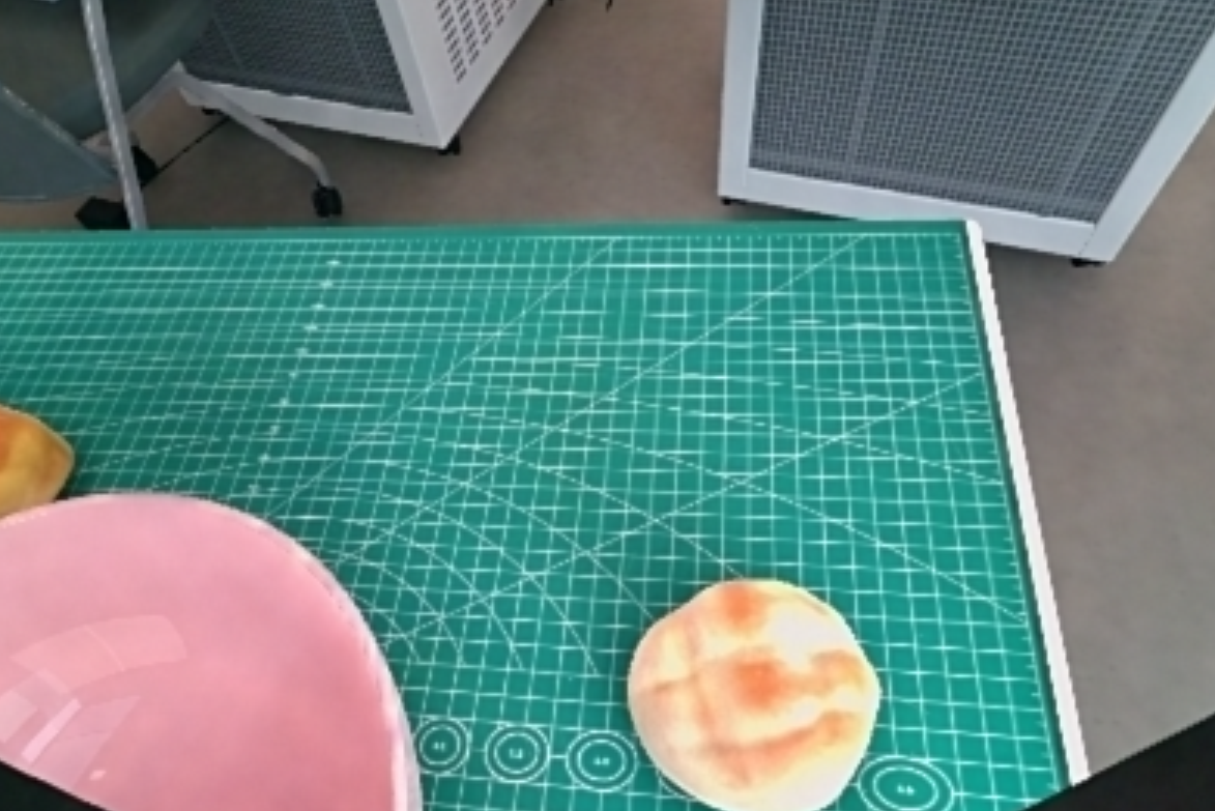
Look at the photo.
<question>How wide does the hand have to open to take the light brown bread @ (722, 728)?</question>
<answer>7.4 centimetres</answer>
